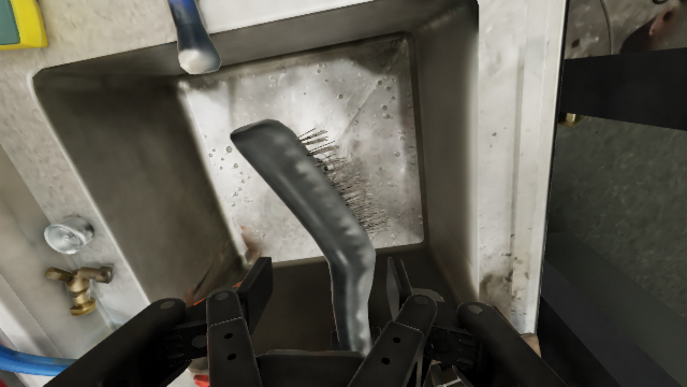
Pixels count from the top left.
Question: The surface at (34,171): more than 10 inches from the lens or not? (Y/N)
Answer: Y

Question: Camera distance of the brass tap at (84,301)?
Answer: 15.7 inches

Question: Is the camera closer to the silver metallic cylinder at (66,234) than to the dark grey wire brush at (264,149)? (Y/N)
Answer: N

Question: The surface at (234,29) is how far from the camera?
Answer: 11.6 inches

Question: Could you estimate how far the surface at (376,246) is from the camera?
Answer: 27.9 inches

Question: Give the range difference of the surface at (670,180) relative to the surface at (70,44).
Answer: 38.3 inches

Question: Say the depth of the surface at (131,326).
Answer: 3.8 inches

Question: Camera-to-surface at (610,167) range?
Answer: 49.5 inches

